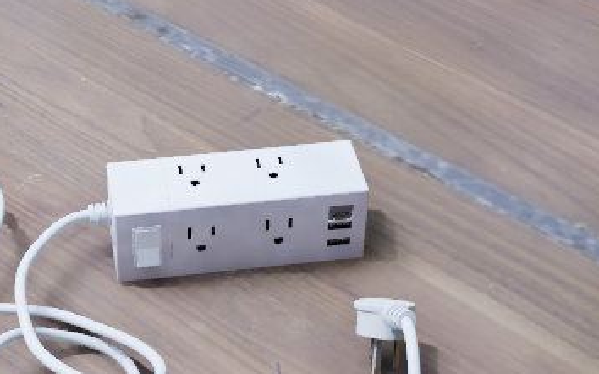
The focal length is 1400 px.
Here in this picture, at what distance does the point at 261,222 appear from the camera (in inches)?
30.24

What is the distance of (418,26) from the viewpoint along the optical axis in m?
0.99

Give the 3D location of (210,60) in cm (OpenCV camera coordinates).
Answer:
(-6.0, -8.6, 94.8)

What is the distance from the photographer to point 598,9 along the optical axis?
101.1 centimetres

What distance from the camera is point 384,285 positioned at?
0.79m

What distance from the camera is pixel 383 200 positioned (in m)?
0.84

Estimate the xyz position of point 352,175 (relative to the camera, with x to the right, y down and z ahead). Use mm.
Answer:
(29, -7, 778)

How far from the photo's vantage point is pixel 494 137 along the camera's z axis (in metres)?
0.89

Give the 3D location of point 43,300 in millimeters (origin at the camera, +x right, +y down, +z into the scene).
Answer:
(-141, 63, 764)

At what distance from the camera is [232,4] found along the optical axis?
1002 millimetres

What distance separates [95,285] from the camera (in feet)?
2.54

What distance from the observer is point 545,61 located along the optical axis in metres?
0.96
